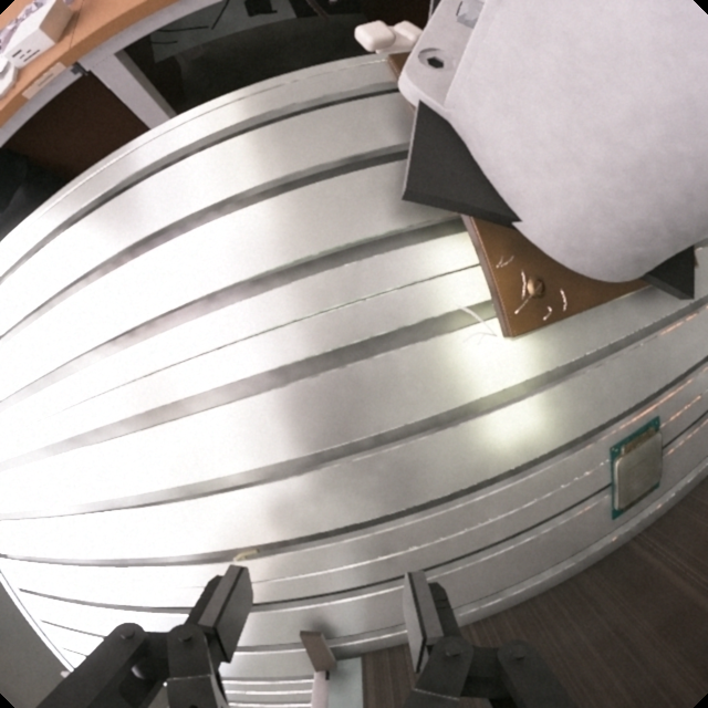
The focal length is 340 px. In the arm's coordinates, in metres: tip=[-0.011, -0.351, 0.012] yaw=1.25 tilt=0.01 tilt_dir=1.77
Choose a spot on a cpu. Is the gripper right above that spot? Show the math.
Cpu: pixel (636, 464)
Spot straight below the gripper: (331, 529)
Gap right in the image ≈ 0.173 m
Gap up in the image ≈ 0.028 m
Image right, in the arm's axes = (cos(yaw), sin(yaw)) = (cos(1.25), sin(1.25)) = (0.315, 0.949)
Image up, in the arm's axes = (-sin(yaw), cos(yaw)) = (-0.949, 0.315)
Move = gap right × image right + gap up × image up = 0.173 × (0.315, 0.949) + 0.028 × (-0.949, 0.315) = (0.028, 0.173) m
Goal = tip + move = (-0.011, -0.351) + (0.028, 0.173) = (0.017, -0.178) m
Length of the move = √(0.028² + 0.173²) = 0.175 m
Lined up (within 0.02 m)? 0.175 ≥ 0.02, so no
